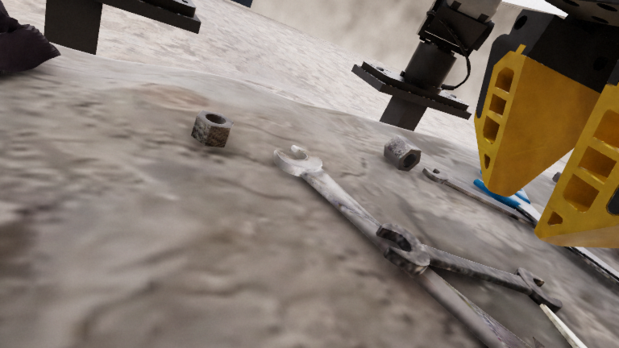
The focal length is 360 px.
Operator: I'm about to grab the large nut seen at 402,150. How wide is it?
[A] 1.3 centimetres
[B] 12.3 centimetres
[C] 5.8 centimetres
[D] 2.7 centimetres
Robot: D
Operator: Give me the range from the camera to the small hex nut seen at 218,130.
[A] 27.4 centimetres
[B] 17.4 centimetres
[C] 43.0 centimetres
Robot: B
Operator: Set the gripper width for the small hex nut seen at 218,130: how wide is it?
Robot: 1.8 centimetres
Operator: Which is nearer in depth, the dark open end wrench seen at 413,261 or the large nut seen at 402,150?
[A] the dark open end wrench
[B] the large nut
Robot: A
